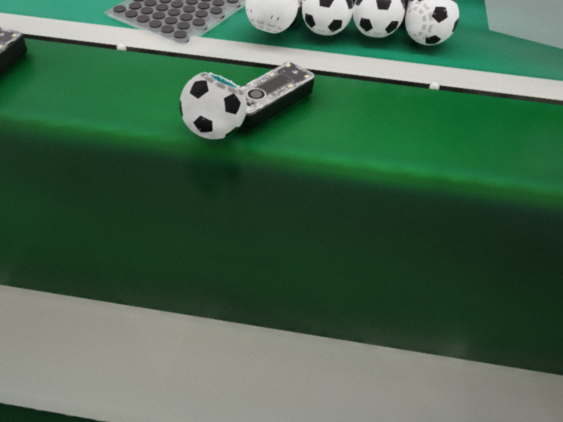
[request] is the camera less than 950 mm away from pixel x=513, y=171
[reply] yep
[request] What's the depth of the soccer ball fan at pixel x=201, y=102 in this frame?
[reply] 460 mm
[request] For this image, determine the depth of pixel x=9, y=145.
[reply] 498 mm
[request] How far apart are pixel x=292, y=400 and the soccer ball fan at pixel x=201, y=102 in real space, point to point?
[reply] 271 mm
[request] For this image, determine the depth of pixel x=292, y=400.
[reply] 347 mm
[request] Estimate the camera's range to pixel x=505, y=91.
[reply] 610 mm
